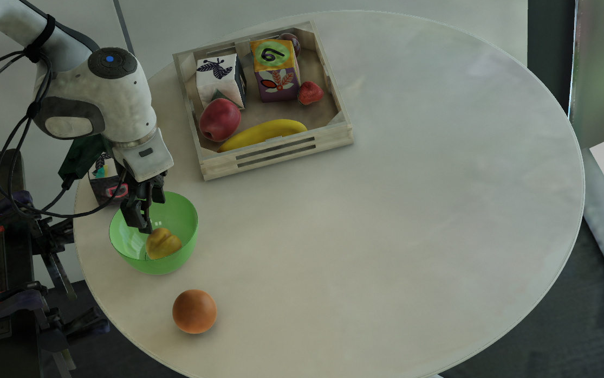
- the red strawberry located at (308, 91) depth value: 2.34 m
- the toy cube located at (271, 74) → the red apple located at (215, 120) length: 0.14 m
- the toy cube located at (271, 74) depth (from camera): 2.34 m
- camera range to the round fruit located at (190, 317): 2.01 m
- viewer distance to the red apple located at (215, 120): 2.29 m
